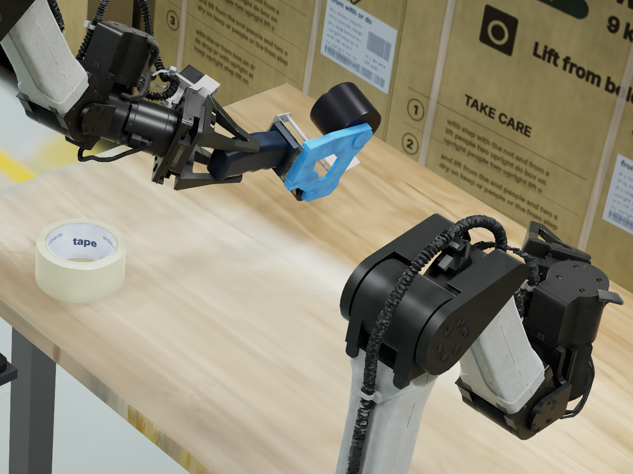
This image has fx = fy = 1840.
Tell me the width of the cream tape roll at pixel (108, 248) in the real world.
0.3 feet
